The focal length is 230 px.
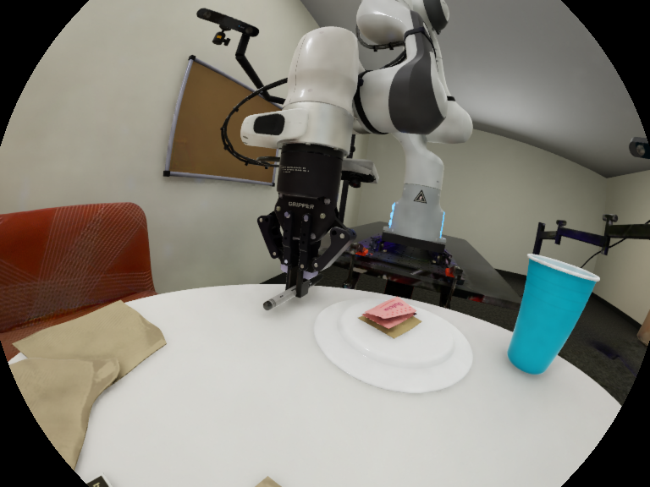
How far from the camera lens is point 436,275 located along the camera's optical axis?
47.6 centimetres

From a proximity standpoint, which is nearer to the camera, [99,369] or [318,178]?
[99,369]

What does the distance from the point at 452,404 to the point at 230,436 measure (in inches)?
6.45

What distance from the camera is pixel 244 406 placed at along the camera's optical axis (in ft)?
0.409

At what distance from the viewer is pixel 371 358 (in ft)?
0.617

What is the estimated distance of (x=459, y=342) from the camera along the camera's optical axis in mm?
220

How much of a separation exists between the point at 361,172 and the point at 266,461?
1.036 feet

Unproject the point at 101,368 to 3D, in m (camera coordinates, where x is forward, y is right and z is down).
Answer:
(0.097, -0.164, 0.092)

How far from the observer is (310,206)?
263 mm

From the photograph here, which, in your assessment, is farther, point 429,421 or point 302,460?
point 429,421

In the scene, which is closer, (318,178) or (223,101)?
(318,178)

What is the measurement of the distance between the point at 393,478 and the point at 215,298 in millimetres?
265

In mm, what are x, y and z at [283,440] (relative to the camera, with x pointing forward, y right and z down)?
(104, -25, 118)

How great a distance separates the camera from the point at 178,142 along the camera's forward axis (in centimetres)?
88.0

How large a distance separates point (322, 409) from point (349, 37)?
0.375 m

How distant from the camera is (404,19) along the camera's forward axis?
0.755ft

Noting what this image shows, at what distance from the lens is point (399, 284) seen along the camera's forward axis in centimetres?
57.9
